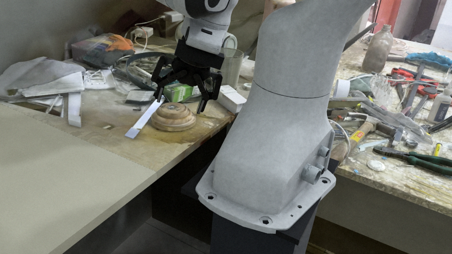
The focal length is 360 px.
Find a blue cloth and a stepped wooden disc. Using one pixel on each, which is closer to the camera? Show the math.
Blue cloth: at (440, 65), depth ~ 150.5 cm
Stepped wooden disc: at (186, 120), depth ~ 74.9 cm
Depths: 74.9 < 150.5
Answer: stepped wooden disc
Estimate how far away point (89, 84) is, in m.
0.891
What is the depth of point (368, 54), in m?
1.396
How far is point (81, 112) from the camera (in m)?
0.776
